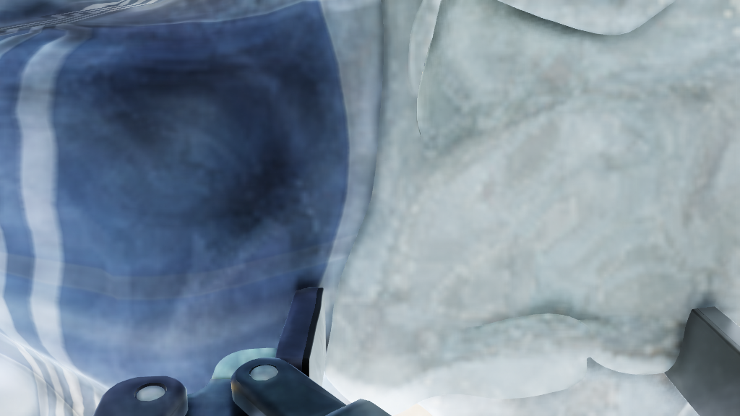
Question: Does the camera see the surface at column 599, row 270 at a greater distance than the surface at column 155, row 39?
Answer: Yep.

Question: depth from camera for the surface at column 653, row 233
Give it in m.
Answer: 0.135 m.

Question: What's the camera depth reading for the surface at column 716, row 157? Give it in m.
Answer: 0.131 m.

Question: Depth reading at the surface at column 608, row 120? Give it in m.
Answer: 0.127 m.

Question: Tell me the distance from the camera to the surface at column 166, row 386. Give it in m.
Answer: 0.107 m.

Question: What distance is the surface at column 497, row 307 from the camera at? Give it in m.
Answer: 0.142 m.

